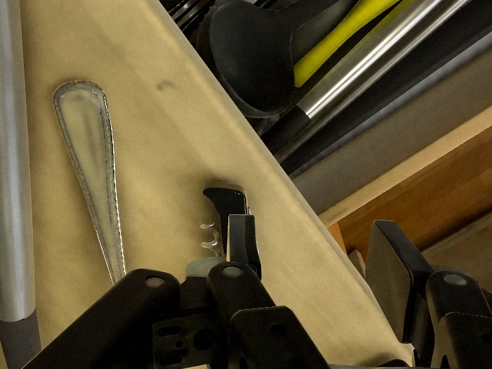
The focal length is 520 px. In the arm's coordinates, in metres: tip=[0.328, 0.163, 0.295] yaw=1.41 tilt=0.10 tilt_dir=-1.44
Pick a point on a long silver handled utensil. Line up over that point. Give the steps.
Long silver handled utensil: pixel (381, 45)
Where the gripper would land: (288, 113)
Gap right in the image: about 0.058 m
Gap up in the image: about 0.048 m
Image right, in the arm's axes = (cos(yaw), sin(yaw)) = (cos(1.41), sin(1.41)) = (0.160, 0.987)
Image up, in the arm's axes = (-sin(yaw), cos(yaw)) = (-0.987, 0.160)
Move = gap right * image right + gap up * image up = 0.058 * (0.160, 0.987) + 0.048 * (-0.987, 0.160) = (-0.038, 0.065) m
Goal = tip + move = (0.328, 0.163) + (-0.038, 0.065) = (0.290, 0.228) m
Length of the move = sqrt((-0.038)^2 + 0.065^2) = 0.075 m
Lined up before moving (within 0.02 m)? 0.075 >= 0.02, so no
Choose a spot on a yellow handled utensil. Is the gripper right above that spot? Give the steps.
Yellow handled utensil: pixel (365, 9)
Where the gripper would land: (288, 113)
Gap right in the image: about 0.047 m
Gap up in the image: about 0.070 m
Image right, in the arm's axes = (cos(yaw), sin(yaw)) = (cos(1.41), sin(1.41)) = (0.160, 0.987)
Image up, in the arm's axes = (-sin(yaw), cos(yaw)) = (-0.987, 0.160)
Move = gap right * image right + gap up * image up = 0.047 * (0.160, 0.987) + 0.070 * (-0.987, 0.160) = (-0.062, 0.058) m
Goal = tip + move = (0.328, 0.163) + (-0.062, 0.058) = (0.266, 0.221) m
Length of the move = sqrt((-0.062)^2 + 0.058^2) = 0.085 m
Lined up (within 0.02 m)? 0.085 >= 0.02, so no
